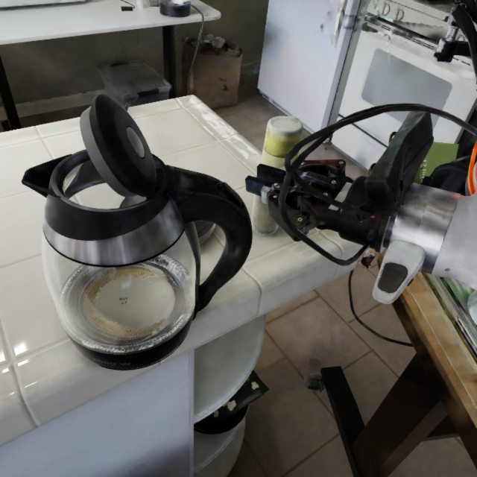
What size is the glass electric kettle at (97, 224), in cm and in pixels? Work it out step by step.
Actual size ≈ 24.2 cm
Endpoints: (28, 169), (203, 307)
Size in pixels = √((203 - 28)² + (307 - 169)²) = 223 px
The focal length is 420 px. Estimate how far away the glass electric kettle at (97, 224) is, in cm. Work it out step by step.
Distance from the camera = focal length · actual size / size in pixels = 420 · 24.2 / 223 = 45.6 cm
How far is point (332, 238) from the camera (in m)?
0.662
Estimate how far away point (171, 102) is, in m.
0.951
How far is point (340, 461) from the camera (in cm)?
130.3
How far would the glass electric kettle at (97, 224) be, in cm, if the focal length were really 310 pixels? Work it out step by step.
Distance from the camera = focal length · actual size / size in pixels = 310 · 24.2 / 223 = 33.6 cm
